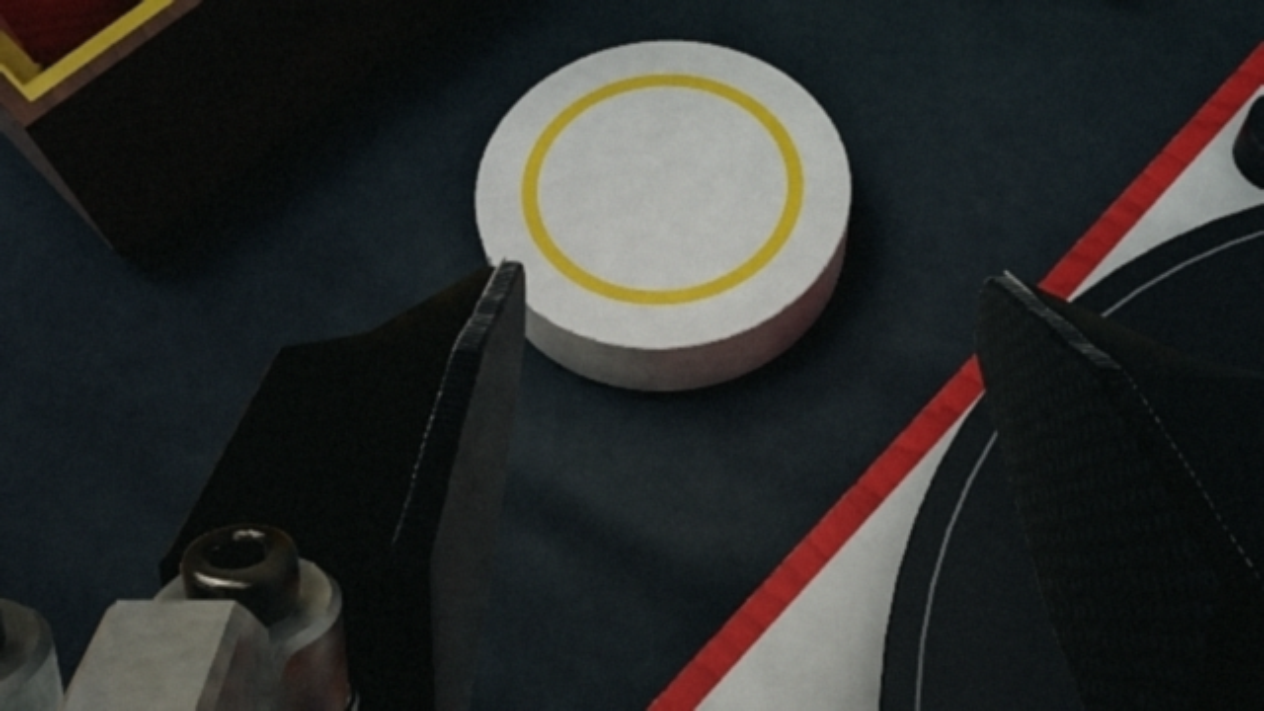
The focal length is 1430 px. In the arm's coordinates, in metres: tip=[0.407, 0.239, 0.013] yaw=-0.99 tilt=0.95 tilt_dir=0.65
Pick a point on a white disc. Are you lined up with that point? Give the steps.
White disc: pixel (617, 178)
Where the gripper would land if lowered straight down: (754, 594)
Offset right in the image ≈ -0.025 m
Offset up in the image ≈ 0.093 m
Image right, in the arm's axes = (cos(yaw), sin(yaw)) = (cos(-0.99), sin(-0.99)) = (0.549, -0.836)
Image up, in the arm's axes = (-sin(yaw), cos(yaw)) = (0.836, 0.549)
Move = offset right · image right + offset up · image up = -0.025 · (0.549, -0.836) + 0.093 · (0.836, 0.549) = (0.064, 0.072) m
Target = tip + move = (0.407, 0.239) + (0.064, 0.072) = (0.471, 0.311) m
Distance to move = √(0.064² + 0.072²) = 0.096 m
Lined up (within 0.02 m)? 0.096 ≥ 0.02, so no
